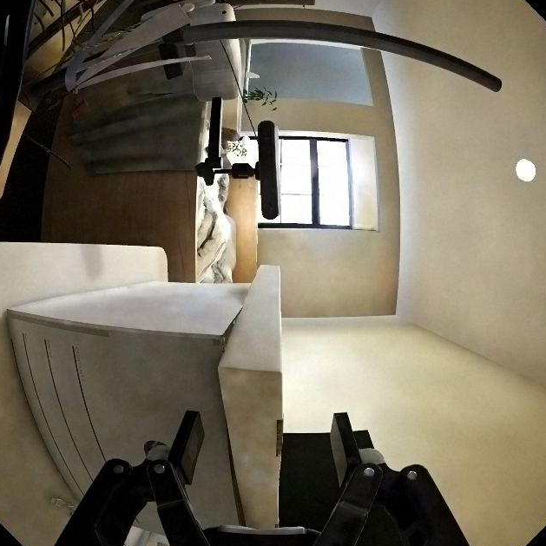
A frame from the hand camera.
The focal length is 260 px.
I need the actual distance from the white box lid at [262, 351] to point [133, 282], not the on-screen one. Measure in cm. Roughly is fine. My estimate is 41 cm.
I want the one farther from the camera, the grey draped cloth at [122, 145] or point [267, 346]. The grey draped cloth at [122, 145], by depth.
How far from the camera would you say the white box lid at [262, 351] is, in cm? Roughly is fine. Estimated at 18 cm.
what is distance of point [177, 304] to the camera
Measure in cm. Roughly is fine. The depth is 25 cm.
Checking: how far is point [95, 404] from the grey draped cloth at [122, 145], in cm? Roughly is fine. Roughly 82 cm.
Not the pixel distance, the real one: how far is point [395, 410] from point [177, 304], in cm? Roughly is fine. roughly 121 cm
